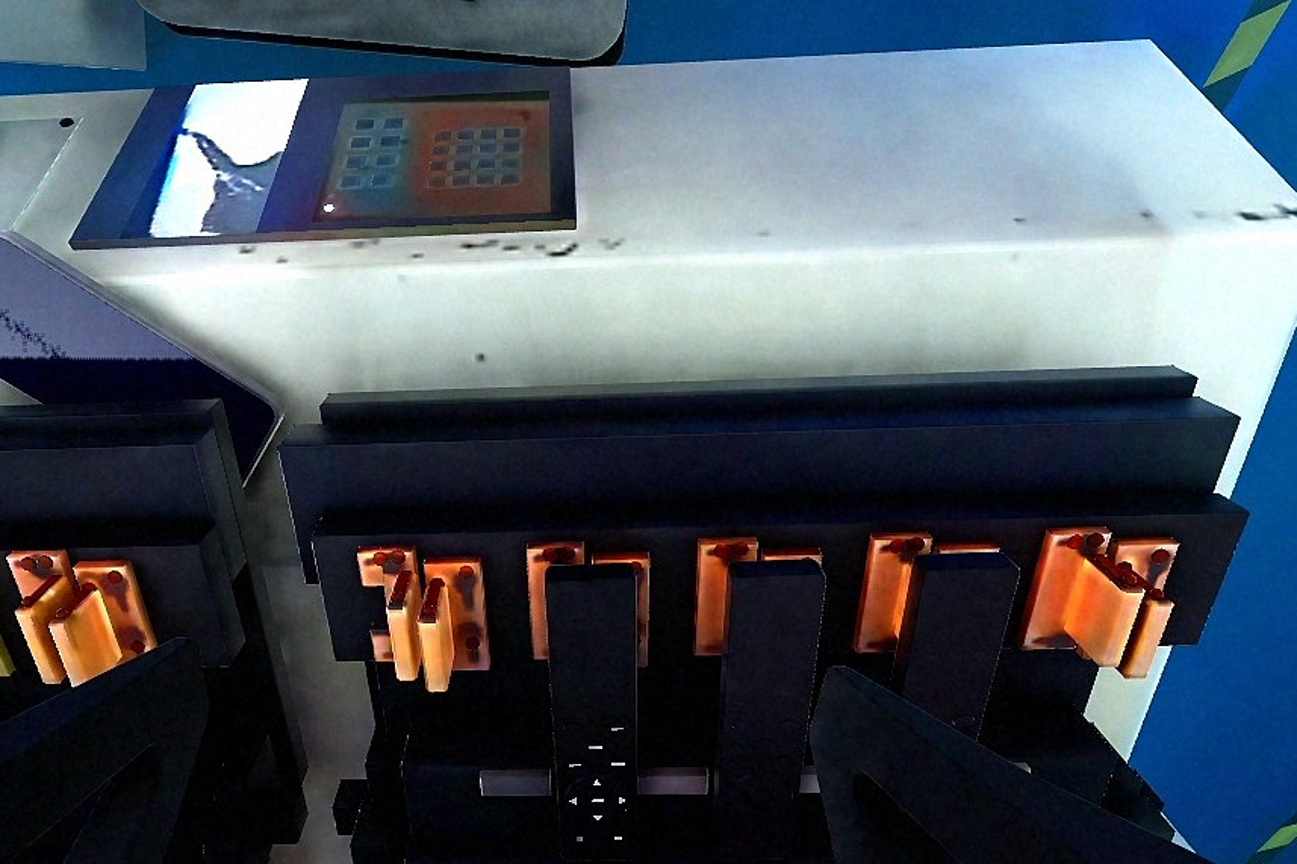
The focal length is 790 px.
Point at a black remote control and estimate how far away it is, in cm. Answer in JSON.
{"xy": [580, 646], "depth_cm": 30.3}
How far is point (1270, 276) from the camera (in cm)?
36.2
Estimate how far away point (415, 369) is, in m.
0.392
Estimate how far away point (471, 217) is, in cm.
38.2
